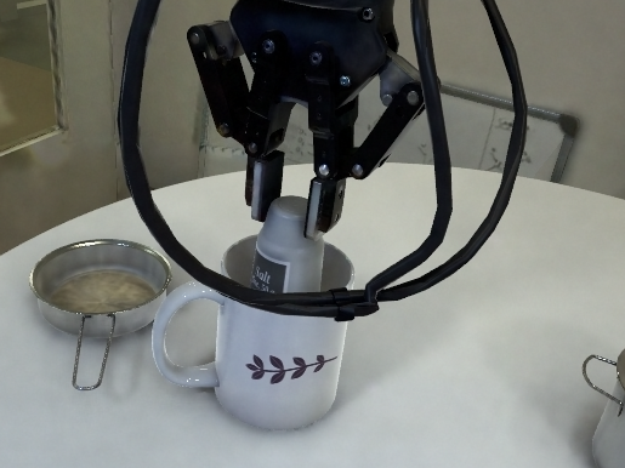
Please compute the straight-line distance between the white mug seen at <265, 380> and the small steel frying pan seen at <134, 292>.
A: 173 mm
B: 110 mm

A

Please compute the straight-line distance between point <97, 28> and point <10, 406>.
A: 1510 mm
B: 838 mm

A

Please compute the straight-line distance between point <476, 351> and point <374, 55>.
A: 178 mm
B: 286 mm
C: 69 mm
D: 111 mm

B

Please compute the straight-line distance between point <472, 21> and point <617, 429>.
A: 2117 mm
B: 1202 mm
C: 6560 mm
D: 3726 mm

B

Is the small steel frying pan seen at <134, 292> more in the foreground than the white mug seen at <265, 380>?
A: No
B: Yes

A

